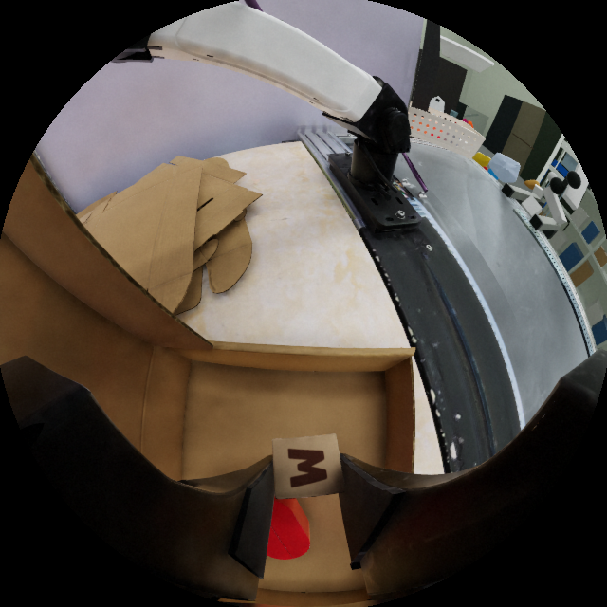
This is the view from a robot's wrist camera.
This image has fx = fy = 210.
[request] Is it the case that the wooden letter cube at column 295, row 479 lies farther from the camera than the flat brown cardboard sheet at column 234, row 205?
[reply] No
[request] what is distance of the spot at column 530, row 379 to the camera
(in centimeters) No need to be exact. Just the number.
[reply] 15
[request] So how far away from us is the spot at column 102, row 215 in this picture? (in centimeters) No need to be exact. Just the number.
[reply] 27
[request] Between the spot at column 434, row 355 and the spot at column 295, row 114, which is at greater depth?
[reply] spot at column 295, row 114
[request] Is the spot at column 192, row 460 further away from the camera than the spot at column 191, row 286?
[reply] No
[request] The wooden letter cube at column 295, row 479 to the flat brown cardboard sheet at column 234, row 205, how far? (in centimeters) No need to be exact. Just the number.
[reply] 28
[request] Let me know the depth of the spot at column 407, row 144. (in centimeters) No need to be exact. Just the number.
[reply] 18
